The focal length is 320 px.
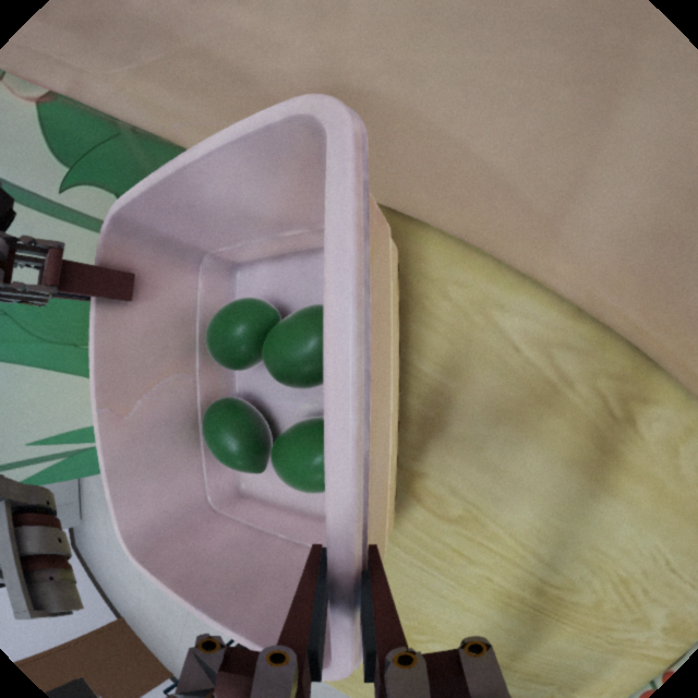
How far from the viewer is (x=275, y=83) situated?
12.1cm

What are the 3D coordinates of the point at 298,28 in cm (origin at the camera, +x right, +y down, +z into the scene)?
(-1.8, -11.5, 7.1)

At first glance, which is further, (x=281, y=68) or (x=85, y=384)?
(x=85, y=384)

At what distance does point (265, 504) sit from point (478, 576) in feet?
0.723

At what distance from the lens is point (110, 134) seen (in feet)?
0.867

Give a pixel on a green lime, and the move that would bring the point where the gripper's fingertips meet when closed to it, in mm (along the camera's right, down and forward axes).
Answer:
(224, 333), offset (-92, -106, 110)

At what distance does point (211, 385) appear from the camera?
26.9 cm

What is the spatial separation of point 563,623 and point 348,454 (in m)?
0.355

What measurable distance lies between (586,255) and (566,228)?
25 mm

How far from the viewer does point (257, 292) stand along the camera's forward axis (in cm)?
28.2

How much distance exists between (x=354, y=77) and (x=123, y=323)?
21.8 centimetres

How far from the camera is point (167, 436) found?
22.8 centimetres

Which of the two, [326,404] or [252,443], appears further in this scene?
[252,443]

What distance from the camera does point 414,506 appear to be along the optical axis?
263 millimetres

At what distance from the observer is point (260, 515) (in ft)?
0.825

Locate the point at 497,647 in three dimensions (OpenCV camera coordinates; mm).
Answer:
(166, 332, 212)

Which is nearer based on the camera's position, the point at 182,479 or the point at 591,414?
the point at 591,414

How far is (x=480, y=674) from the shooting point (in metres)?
0.041
